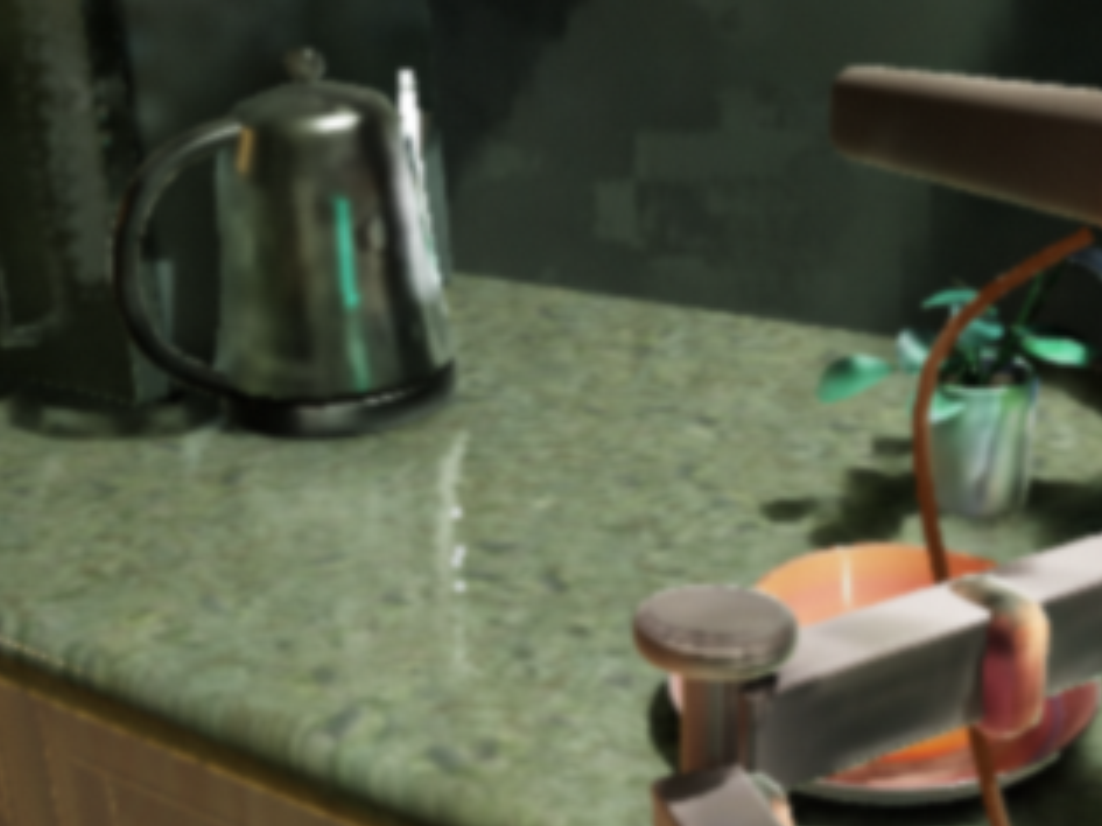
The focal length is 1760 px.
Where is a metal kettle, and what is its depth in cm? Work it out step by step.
Location: (369, 309)
Endpoints: (260, 94), (297, 440)
Span in the image = √((297 − 260)² + (440 − 94)²) = 348 px
Real span ≈ 22.7 cm
Distance from the camera = focal length × real span / span in the image = 1760 × 22.7 / 348 = 114.8 cm
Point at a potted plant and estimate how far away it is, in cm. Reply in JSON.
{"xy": [995, 449], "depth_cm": 96.2}
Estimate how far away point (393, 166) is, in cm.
115.3
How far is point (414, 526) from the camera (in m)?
1.02
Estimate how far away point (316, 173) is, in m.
1.12
